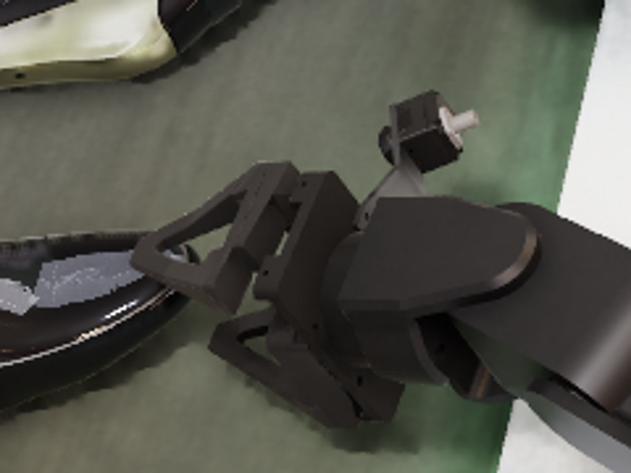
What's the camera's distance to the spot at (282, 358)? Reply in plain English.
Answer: In this image, the depth of the spot at (282, 358) is roughly 82.3 centimeters.
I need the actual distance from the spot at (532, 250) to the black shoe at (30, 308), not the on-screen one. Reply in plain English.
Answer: The straight-line distance between the spot at (532, 250) and the black shoe at (30, 308) is 26.3 centimeters.
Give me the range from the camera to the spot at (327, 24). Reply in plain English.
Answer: The spot at (327, 24) has a depth from the camera of 106.2 centimeters.
